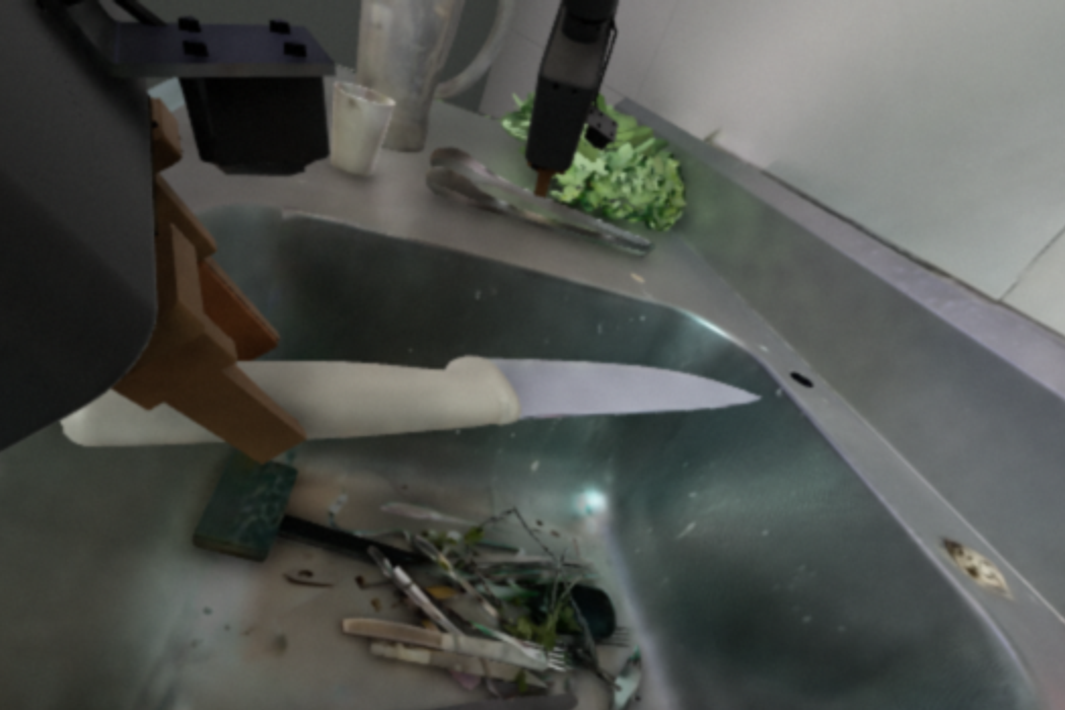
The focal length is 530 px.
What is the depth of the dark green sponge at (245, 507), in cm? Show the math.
True size: about 6.7 cm
Opposite edges: (211, 496), (281, 519)
Size in pixels = sqrt((281 - 211)^2 + (519 - 496)^2) = 74 px
Depth = focal length * true size / size in pixels = 530 * 6.7 / 74 = 48.0 cm
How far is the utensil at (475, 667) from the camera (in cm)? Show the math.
True size: about 16.2 cm
Opposite edges: (373, 643), (547, 685)
Size in pixels = sqrt((547 - 373)^2 + (685 - 643)^2) = 179 px
Depth = focal length * true size / size in pixels = 530 * 16.2 / 179 = 48.0 cm
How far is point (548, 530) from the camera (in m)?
0.639
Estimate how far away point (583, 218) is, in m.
0.632
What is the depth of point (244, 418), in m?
0.125
